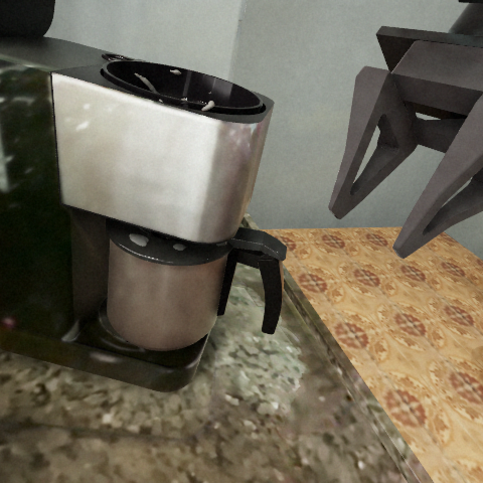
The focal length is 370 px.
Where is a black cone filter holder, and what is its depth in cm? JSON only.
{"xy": [116, 71], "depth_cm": 31.7}
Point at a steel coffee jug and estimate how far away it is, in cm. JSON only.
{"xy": [145, 265], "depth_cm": 33.8}
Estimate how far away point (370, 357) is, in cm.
180.8
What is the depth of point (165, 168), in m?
0.28
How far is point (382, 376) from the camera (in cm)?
172.2
